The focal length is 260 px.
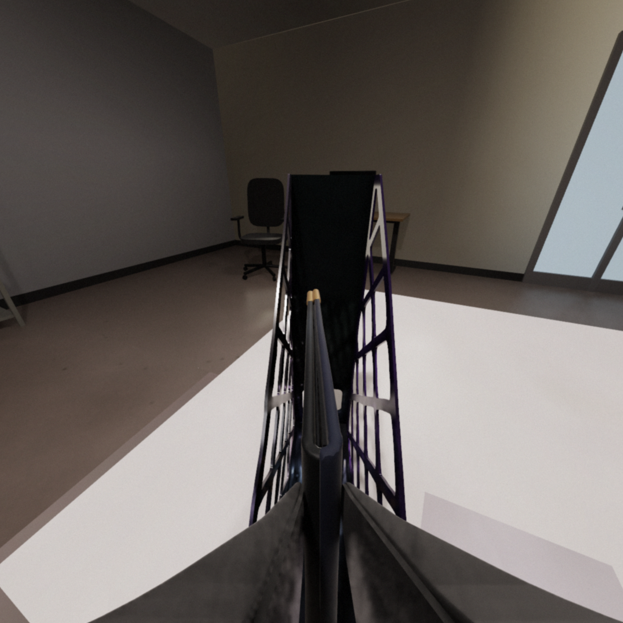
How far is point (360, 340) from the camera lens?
53.5 cm

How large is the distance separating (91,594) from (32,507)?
119.0 centimetres

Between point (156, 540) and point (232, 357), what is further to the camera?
point (232, 357)

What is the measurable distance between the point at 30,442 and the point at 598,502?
1824mm

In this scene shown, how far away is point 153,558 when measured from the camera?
0.732 feet

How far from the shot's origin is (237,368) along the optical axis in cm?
45.0

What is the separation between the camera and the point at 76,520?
24.7 centimetres

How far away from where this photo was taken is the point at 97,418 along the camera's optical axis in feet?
4.164

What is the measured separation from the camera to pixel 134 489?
27.2 centimetres

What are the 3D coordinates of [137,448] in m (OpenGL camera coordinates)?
(-0.213, -0.168, -0.315)

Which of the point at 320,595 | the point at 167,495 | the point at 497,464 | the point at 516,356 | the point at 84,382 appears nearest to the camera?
the point at 320,595

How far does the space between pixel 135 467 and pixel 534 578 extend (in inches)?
15.66

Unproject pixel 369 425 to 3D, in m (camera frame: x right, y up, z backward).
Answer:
(0.080, -0.155, -0.348)

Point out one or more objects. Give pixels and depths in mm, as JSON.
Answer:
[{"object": "dark magazine file holder", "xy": [337, 239], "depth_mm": 238}, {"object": "black notebook", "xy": [319, 385], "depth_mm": 98}]

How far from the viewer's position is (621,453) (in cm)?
31.5

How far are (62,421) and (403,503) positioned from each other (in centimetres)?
174.4

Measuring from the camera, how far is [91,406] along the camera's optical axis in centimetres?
133.3

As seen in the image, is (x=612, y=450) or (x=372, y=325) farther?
(x=612, y=450)
